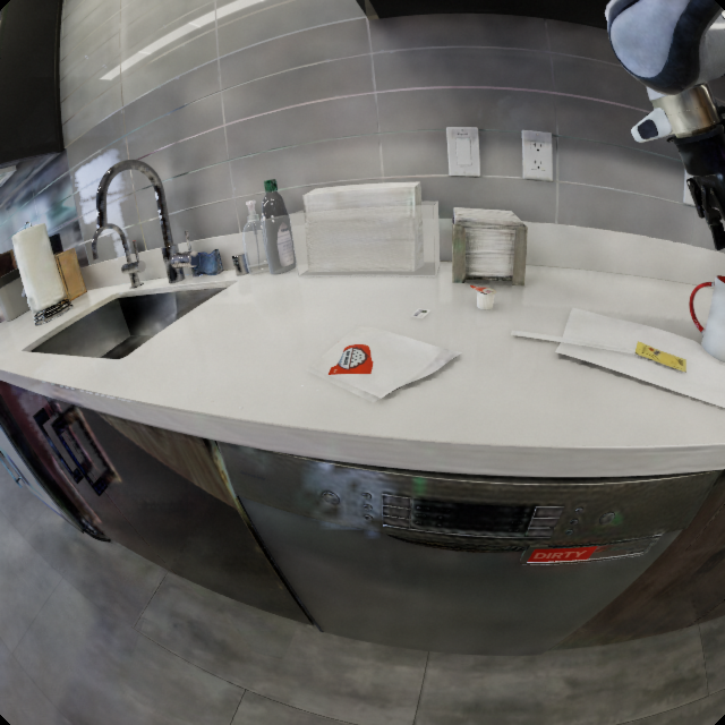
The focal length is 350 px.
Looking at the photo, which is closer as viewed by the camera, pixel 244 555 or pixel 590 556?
pixel 590 556

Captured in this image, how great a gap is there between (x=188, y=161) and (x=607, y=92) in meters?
1.08

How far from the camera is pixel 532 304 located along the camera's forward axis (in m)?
0.52

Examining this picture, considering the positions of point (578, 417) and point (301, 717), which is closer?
point (578, 417)

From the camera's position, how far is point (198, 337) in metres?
0.52

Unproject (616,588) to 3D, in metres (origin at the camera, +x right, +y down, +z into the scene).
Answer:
(0.393, 0.349, 0.355)

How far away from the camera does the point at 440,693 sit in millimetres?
600

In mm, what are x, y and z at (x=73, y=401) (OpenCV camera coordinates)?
(-484, 65, 439)

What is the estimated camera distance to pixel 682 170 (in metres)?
0.49

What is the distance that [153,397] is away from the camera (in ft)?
1.24

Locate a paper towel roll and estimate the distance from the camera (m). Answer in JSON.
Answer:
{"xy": [27, 241], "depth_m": 0.700}

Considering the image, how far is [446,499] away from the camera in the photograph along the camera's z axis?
0.31 metres

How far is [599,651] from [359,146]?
1491 millimetres

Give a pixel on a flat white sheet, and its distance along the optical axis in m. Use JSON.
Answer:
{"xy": [704, 384], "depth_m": 0.280}

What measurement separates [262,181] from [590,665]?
160.0 centimetres

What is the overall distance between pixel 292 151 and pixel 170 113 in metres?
0.43

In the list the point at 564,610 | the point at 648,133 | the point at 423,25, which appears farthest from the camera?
the point at 423,25

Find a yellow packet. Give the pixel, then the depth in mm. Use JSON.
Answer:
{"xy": [654, 355], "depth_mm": 340}

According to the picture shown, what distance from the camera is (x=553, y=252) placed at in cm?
69.3

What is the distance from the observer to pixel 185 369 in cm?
43.0
